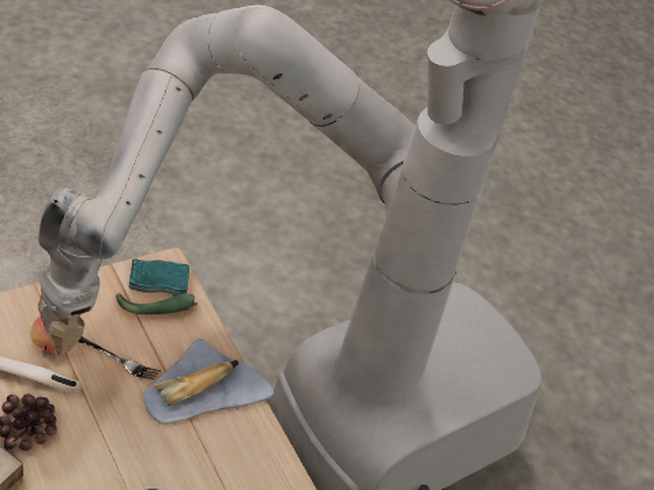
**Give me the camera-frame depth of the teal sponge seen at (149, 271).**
~2.05 m

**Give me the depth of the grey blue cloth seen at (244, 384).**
~1.93 m

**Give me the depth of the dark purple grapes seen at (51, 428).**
~1.78 m

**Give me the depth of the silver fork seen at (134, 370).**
~1.91 m

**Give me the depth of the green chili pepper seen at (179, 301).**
~2.00 m

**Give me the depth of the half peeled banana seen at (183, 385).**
~1.86 m

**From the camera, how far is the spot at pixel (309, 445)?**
~2.22 m

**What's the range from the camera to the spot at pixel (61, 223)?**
~1.58 m

